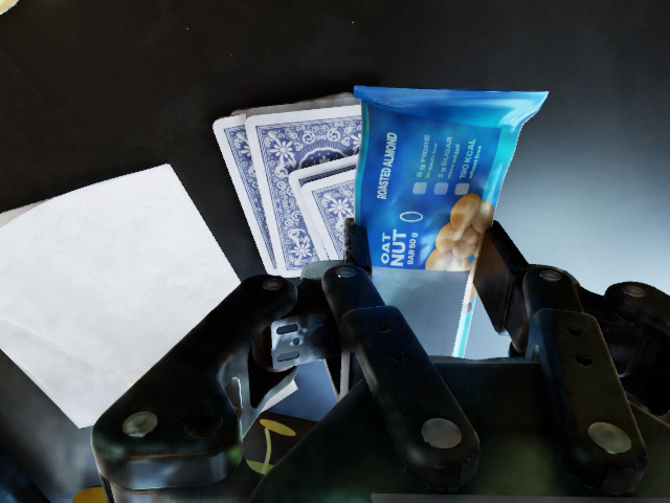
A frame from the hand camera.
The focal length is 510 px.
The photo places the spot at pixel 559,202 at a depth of 25 centimeters.
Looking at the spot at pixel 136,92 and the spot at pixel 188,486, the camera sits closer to the spot at pixel 188,486.
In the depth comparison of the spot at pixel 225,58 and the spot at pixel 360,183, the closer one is the spot at pixel 360,183.
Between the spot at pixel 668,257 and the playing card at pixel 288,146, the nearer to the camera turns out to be the playing card at pixel 288,146.
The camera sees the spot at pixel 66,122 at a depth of 22 centimeters.
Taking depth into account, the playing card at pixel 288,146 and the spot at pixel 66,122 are 10 centimeters apart.
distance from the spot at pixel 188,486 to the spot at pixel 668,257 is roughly 27 centimeters
